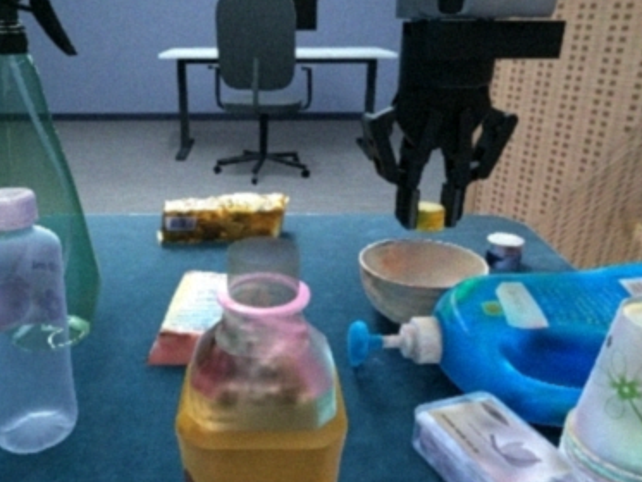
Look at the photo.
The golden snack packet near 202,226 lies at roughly 0.717 m from the camera.
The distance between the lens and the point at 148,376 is 0.456 m.
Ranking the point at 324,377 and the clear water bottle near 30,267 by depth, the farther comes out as the clear water bottle near 30,267.
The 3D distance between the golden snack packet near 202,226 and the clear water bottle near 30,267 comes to 0.396 m.
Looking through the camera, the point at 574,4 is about 1.077 m away.
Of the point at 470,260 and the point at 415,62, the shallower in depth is the point at 415,62.
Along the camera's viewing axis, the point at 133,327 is 0.525 m out.
